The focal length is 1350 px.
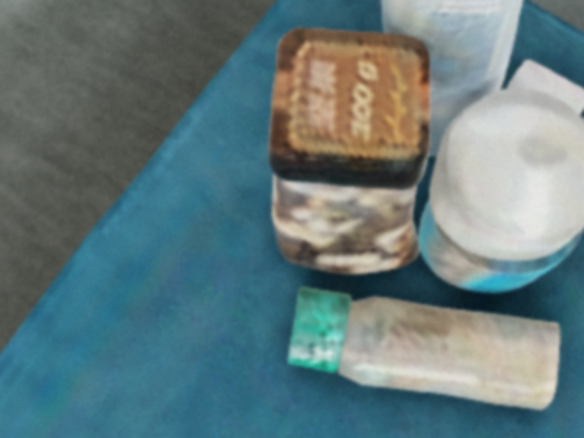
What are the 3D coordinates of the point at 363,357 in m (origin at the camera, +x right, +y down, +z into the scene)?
(0.030, 0.058, 0.564)

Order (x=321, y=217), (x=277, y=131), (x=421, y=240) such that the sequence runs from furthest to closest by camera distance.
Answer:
(x=421, y=240)
(x=321, y=217)
(x=277, y=131)

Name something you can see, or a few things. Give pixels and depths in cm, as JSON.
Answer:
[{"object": "green capped spice jar", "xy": [507, 352], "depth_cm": 56.4}]

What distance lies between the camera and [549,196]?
545 mm

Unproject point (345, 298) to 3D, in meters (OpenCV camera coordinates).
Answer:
(0.023, 0.034, 0.576)

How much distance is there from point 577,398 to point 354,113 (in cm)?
17.1

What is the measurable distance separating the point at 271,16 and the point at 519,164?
17.4 cm

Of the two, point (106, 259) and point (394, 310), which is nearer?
point (394, 310)

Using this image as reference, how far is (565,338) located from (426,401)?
71 mm

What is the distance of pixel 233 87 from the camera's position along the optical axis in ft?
2.13

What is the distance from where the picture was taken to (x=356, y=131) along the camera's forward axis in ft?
1.72

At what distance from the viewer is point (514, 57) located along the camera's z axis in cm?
66.2

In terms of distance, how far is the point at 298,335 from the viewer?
56.7 cm

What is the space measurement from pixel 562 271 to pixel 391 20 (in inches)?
5.90

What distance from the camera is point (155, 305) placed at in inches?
23.82

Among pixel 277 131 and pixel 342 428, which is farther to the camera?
pixel 342 428

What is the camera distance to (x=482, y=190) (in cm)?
54.5

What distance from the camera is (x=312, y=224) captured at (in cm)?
57.1
